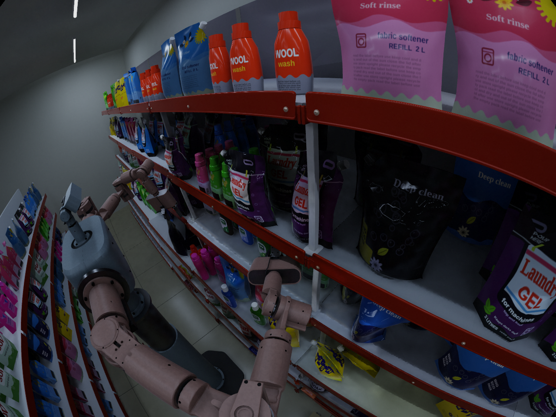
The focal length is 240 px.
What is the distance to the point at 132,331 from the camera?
49.2cm

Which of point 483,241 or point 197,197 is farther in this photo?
point 197,197

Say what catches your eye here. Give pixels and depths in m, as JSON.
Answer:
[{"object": "yellow refill pouch", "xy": [333, 365], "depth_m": 0.728}, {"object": "purple pouch", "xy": [245, 176], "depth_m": 0.624}, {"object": "black refill pouch", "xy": [419, 218], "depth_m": 0.392}]

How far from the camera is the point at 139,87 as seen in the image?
1184mm

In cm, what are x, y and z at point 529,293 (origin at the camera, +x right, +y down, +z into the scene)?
(44.7, 15.2, 22.8)

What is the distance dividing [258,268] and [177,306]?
5.909 ft

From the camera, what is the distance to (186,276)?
1760 mm

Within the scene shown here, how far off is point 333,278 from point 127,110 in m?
1.576

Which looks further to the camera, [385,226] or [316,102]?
[385,226]

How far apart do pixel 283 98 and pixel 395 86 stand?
0.196 m

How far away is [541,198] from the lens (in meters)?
0.264

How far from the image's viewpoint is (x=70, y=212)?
52.0 centimetres

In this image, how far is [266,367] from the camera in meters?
0.351

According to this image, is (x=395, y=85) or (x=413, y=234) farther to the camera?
(x=413, y=234)

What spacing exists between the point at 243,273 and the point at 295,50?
2.860 feet

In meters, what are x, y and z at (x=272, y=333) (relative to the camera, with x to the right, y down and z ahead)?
(-0.011, 0.247, 0.422)

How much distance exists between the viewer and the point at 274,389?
33.3 cm

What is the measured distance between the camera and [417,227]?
397mm
